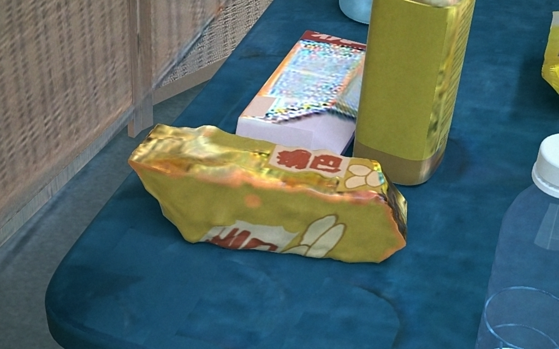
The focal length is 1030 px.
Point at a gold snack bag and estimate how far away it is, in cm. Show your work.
Location: (219, 191)
Opposite edges: (137, 174), (406, 216)
Span in the image = sqrt((406 - 137)^2 + (216 - 174)^2) = 272 px
Actual span: about 17.4 cm
Distance from the camera = focal length * actual span / span in the image = 1030 * 17.4 / 272 = 65.9 cm
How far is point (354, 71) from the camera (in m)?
0.797
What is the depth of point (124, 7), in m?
1.828
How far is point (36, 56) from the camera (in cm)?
161.8
